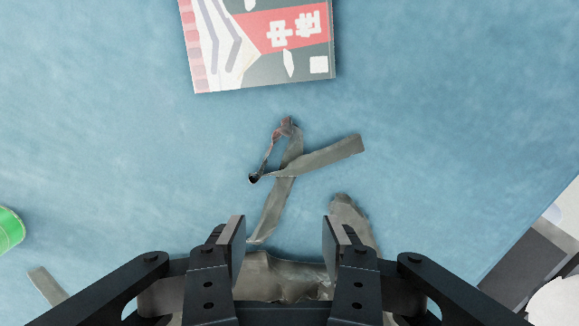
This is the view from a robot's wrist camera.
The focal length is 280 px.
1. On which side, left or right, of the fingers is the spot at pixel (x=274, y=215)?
left
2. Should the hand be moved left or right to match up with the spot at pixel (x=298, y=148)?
right
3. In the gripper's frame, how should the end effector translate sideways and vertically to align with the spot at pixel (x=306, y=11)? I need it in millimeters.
right by 21 millimeters, up by 157 millimeters
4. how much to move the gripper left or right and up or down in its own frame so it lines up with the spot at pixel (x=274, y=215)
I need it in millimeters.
left by 13 millimeters, down by 65 millimeters
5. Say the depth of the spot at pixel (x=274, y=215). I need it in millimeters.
361 millimeters
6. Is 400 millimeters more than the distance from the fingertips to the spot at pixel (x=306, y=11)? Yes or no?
yes
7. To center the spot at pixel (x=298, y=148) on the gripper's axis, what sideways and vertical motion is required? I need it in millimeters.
right by 15 millimeters, up by 22 millimeters
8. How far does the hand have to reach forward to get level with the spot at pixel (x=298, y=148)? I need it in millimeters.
191 millimeters
